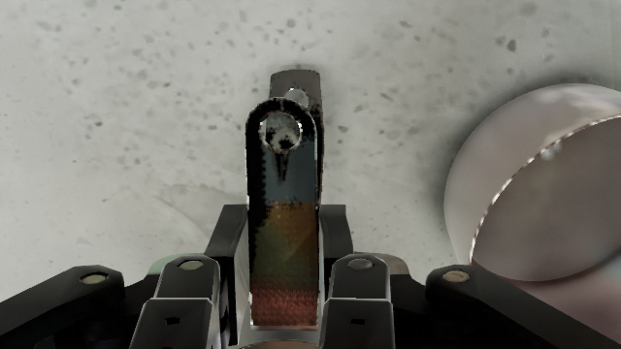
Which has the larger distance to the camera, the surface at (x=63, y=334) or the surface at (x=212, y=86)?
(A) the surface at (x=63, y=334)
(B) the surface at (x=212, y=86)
(B)
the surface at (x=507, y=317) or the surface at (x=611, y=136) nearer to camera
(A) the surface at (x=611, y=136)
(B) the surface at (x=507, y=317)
(B)
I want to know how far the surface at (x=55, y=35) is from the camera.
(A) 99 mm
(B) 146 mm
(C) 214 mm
(C)
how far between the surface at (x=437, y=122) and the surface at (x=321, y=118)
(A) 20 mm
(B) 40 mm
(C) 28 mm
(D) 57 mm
(B)
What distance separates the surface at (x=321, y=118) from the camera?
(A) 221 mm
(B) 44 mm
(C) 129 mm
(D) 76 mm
(A)
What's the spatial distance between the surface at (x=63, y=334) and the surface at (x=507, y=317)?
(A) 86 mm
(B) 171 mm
(A)
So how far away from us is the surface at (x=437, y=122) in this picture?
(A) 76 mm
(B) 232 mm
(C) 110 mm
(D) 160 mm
(B)
